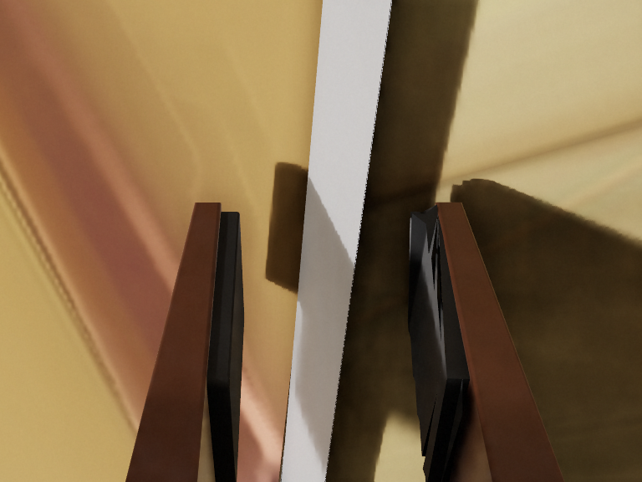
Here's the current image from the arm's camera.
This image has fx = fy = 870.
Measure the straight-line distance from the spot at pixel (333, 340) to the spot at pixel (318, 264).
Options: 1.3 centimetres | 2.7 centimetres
1.3 centimetres

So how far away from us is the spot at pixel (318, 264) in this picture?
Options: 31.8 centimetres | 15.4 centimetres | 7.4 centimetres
15.4 centimetres

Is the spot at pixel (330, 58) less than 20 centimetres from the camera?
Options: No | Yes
Yes

